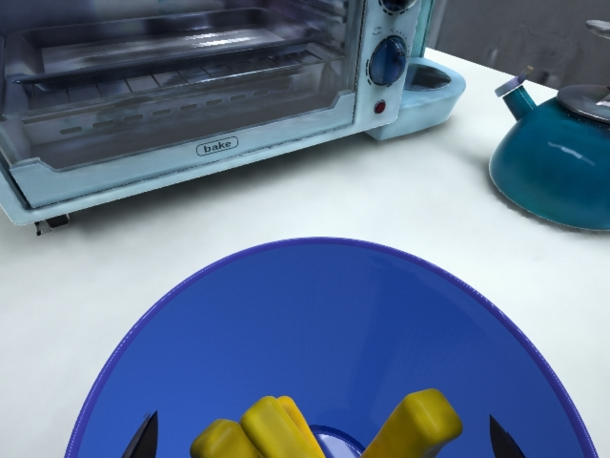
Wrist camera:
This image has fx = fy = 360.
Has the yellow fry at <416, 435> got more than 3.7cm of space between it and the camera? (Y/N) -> Y
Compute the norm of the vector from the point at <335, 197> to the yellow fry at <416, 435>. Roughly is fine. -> About 24cm, straight-line.
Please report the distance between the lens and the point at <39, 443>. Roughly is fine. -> It's 16cm away.
